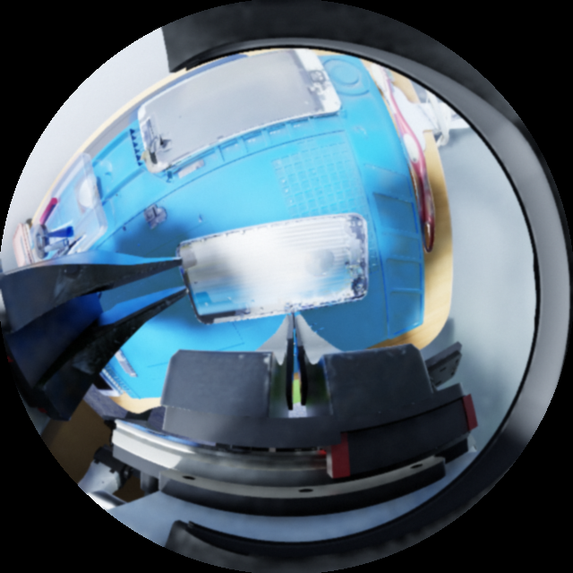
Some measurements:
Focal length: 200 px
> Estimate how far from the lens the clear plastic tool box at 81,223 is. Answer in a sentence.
The camera depth at the clear plastic tool box at 81,223 is 11.6cm.
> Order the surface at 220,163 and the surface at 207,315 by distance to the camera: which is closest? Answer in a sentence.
In the comparison between the surface at 220,163 and the surface at 207,315, the closer to the camera is the surface at 220,163.
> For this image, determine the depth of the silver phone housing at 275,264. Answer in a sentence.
Measured from the camera, the silver phone housing at 275,264 is 15.8cm away.
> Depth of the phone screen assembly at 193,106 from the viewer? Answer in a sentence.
The phone screen assembly at 193,106 lies at roughly 9.2cm from the camera.
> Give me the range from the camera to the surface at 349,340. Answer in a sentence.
Seen from the camera, the surface at 349,340 lies at a depth of 19.7cm.
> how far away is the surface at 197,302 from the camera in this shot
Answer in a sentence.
The camera depth at the surface at 197,302 is 16.5cm.
